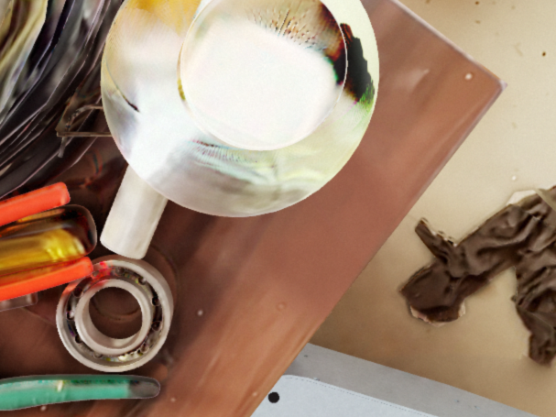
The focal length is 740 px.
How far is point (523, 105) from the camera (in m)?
1.081
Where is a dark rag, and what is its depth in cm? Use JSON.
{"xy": [510, 243], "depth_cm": 108.0}
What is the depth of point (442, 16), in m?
1.068
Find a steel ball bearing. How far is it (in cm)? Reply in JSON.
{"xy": [157, 323], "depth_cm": 37.4}
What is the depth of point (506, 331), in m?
1.122
